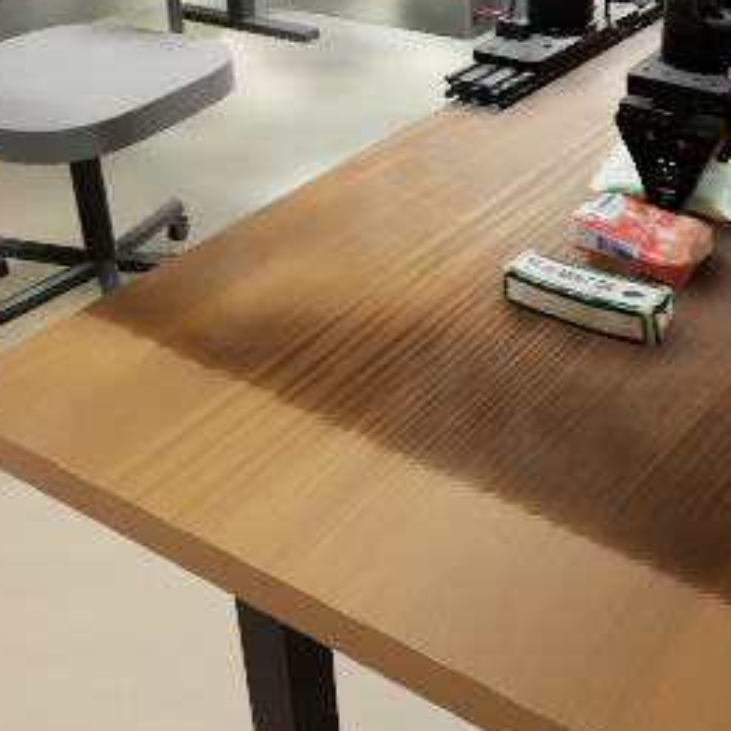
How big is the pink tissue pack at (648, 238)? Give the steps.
Real span ≈ 8.2 cm
Edge pixels: (574, 211), (702, 259)
Apparent span = √((702 - 574)² + (259 - 211)²) = 137 px
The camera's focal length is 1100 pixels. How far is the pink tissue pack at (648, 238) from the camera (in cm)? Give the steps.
Distance = focal length · real span / apparent span = 1100 · 8.2 / 137 = 65.8 cm
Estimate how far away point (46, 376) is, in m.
0.578
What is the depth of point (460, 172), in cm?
80.2
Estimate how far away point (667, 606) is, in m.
0.431
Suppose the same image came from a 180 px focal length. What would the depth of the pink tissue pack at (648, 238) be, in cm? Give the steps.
Distance = focal length · real span / apparent span = 180 · 8.2 / 137 = 10.8 cm
